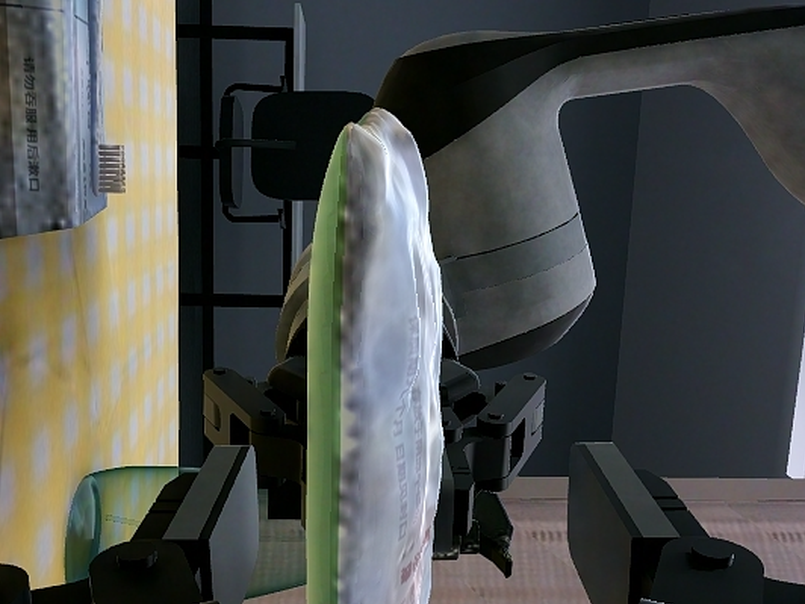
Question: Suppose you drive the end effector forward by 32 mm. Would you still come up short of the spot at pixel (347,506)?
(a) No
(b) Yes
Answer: a

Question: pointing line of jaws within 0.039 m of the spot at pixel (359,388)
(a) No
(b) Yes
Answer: b

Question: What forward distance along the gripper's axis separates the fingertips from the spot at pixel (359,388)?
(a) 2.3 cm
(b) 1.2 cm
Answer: a

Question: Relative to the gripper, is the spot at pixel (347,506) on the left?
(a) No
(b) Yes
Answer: b

